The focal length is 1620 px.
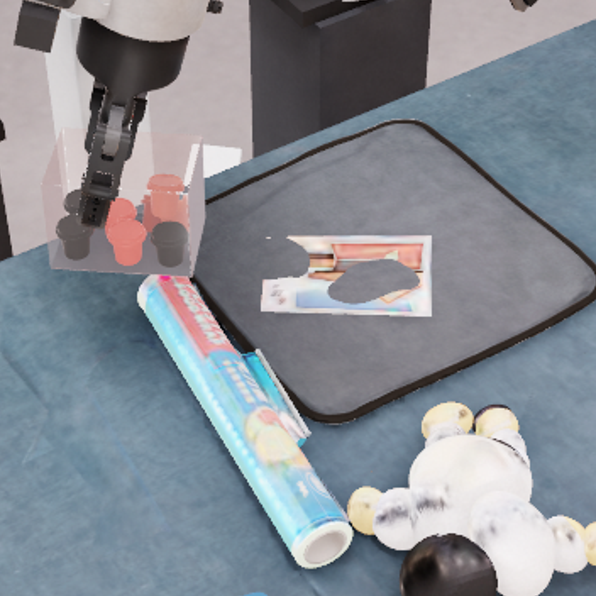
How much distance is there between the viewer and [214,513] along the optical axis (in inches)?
46.73

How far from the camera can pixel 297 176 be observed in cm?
144.5

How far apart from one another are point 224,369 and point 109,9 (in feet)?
1.009

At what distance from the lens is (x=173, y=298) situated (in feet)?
4.217

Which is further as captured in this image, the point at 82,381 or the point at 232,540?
the point at 82,381

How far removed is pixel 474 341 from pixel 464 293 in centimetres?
5.5

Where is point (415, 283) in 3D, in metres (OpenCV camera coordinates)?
(0.098, -0.012, 1.354)

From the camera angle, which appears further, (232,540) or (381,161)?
(381,161)

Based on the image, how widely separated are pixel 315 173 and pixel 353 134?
72mm

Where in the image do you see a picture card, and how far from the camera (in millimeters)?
(415, 254), 1378 millimeters

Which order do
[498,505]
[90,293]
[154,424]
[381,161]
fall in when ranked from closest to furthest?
[498,505]
[154,424]
[90,293]
[381,161]

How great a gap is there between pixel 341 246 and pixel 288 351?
13.2cm

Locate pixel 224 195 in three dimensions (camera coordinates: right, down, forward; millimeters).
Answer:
(-65, -91, 1435)

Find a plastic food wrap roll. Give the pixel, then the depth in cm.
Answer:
(319, 517), 112.8 cm

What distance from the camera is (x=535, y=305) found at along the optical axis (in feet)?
4.380

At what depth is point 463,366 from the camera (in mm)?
1287

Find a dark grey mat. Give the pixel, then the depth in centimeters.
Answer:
(476, 285), 135.2 centimeters

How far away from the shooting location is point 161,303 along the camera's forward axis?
4.223 ft

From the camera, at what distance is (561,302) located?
133.8 cm

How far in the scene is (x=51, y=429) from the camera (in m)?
1.245
